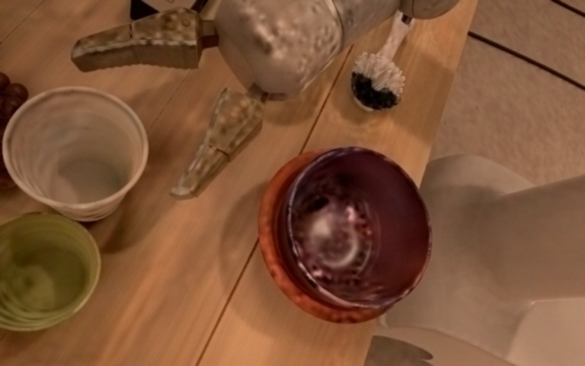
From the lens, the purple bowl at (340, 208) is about 0.439 m away.
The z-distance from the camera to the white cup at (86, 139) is 0.351 m.
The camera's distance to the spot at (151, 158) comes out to 0.408 m.
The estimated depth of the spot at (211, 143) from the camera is 0.302 m.
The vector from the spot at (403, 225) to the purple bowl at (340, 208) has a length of 0.066 m.
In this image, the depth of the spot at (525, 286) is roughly 0.626 m.
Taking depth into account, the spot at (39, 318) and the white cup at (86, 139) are 0.143 m apart.
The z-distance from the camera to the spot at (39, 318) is 0.304 m.
